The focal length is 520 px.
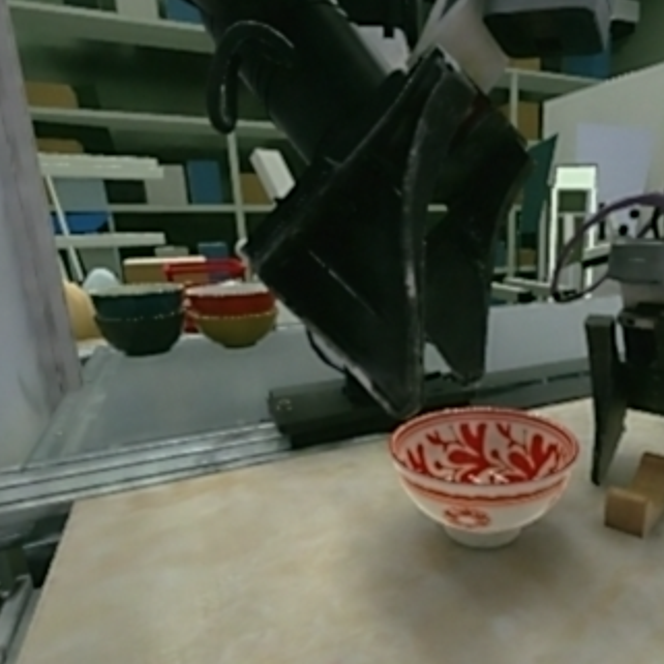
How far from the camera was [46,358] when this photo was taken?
26.31 inches

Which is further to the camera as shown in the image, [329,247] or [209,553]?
[209,553]

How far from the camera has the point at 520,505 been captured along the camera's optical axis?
25.9 centimetres

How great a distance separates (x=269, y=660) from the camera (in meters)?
0.242

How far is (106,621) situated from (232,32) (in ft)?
0.904

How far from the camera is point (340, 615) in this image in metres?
0.262

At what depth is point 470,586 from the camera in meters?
0.266

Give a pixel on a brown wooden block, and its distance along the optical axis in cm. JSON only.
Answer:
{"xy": [646, 489], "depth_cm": 31.8}

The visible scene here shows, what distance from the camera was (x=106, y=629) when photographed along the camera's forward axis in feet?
0.923

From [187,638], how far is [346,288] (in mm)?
189

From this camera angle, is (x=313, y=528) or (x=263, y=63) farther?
(x=313, y=528)

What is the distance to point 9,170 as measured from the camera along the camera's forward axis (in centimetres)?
63.2

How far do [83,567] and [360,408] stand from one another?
23.2 cm

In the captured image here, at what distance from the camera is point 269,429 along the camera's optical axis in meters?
0.527

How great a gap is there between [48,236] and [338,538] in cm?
48.9

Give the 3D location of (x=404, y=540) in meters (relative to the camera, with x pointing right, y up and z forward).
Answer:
(0.049, -0.131, 0.317)

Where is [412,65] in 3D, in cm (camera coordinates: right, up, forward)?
(3.3, 9.6, 19.5)
